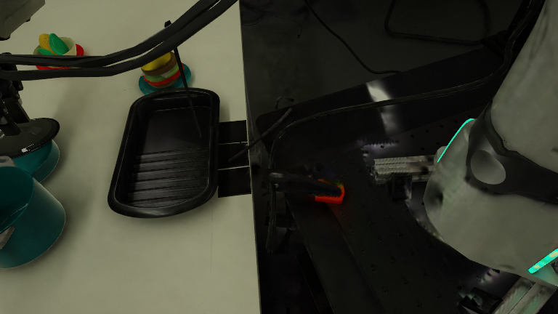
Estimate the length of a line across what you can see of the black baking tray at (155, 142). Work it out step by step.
Real size ≈ 15.3 cm
Opposite edges: (119, 151), (217, 154)
Size in pixels = sqrt((217 - 119)^2 + (154 - 151)^2) = 98 px
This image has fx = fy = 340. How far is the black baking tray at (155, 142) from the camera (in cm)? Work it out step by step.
Depth = focal length * real size / size in pixels = 340 * 15.3 / 98 = 53.1 cm
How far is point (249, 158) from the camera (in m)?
0.543
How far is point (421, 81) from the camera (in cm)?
59.0
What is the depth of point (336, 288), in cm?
39.3
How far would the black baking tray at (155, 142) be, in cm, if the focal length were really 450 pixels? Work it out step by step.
Depth = focal length * real size / size in pixels = 450 * 15.3 / 98 = 70.3 cm
